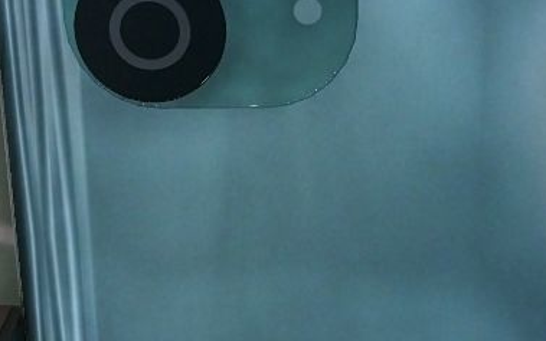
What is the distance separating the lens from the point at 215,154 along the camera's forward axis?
0.494 feet

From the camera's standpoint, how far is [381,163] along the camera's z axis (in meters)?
0.150

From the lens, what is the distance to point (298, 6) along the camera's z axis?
0.471 ft

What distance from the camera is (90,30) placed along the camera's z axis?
0.145m

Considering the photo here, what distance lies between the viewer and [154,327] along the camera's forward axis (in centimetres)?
15.8

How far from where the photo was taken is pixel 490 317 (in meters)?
0.157

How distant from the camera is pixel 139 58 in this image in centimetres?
14.5

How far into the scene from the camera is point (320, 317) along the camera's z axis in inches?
6.19

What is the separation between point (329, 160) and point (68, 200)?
3.0 centimetres

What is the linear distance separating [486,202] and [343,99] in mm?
20

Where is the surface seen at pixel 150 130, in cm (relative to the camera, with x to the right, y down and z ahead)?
(-1.4, -0.4, 15.0)

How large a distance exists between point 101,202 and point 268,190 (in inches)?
0.75

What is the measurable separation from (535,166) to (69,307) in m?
0.057

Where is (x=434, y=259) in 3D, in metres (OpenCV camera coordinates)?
(0.019, 0.010, 0.154)

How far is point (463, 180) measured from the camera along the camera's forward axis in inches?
5.94

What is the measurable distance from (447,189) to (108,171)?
0.126ft

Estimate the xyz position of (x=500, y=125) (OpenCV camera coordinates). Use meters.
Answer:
(0.025, -0.005, 0.148)
